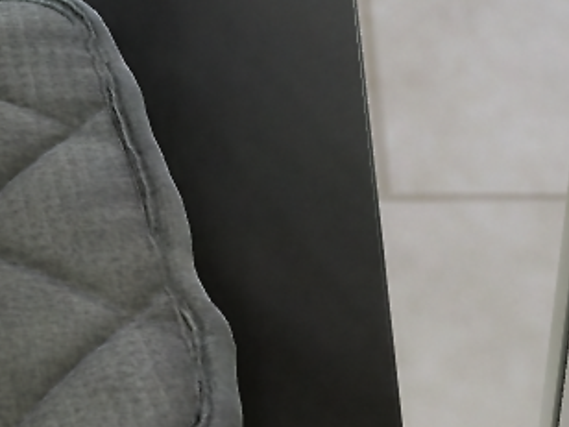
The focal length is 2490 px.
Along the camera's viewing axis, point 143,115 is 64 centimetres out.
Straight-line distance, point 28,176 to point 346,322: 9 centimetres.
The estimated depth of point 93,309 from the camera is 58 centimetres.
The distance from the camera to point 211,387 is 56 centimetres.
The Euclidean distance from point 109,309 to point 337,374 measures 6 centimetres.
